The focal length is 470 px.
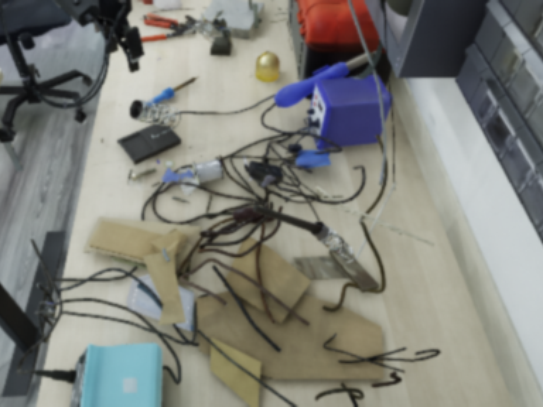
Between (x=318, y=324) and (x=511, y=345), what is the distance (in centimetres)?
30.5

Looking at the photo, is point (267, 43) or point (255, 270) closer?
point (255, 270)

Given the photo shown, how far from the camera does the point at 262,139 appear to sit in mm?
1135

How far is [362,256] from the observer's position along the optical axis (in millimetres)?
946

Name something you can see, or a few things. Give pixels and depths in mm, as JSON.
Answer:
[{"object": "blue soldering iron", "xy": [167, 95], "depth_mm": 1185}, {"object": "blue hot air gun", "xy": [299, 89], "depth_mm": 1113}]

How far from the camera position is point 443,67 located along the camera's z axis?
83.4cm

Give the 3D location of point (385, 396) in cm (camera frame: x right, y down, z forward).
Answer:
(18.3, 31.2, 78.0)

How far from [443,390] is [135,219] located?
0.647 metres

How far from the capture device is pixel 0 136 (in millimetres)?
1228

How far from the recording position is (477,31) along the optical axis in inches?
30.92

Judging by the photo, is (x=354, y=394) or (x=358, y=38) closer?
(x=354, y=394)

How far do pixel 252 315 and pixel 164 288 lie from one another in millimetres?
162

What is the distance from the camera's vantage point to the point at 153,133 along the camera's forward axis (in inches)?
43.34

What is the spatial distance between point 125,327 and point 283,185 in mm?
447

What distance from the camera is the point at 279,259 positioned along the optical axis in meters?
0.902

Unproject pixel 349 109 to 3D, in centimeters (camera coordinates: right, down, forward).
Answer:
(16.8, -20.3, 103.3)

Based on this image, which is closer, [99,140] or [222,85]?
[99,140]

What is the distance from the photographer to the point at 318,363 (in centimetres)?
79.4
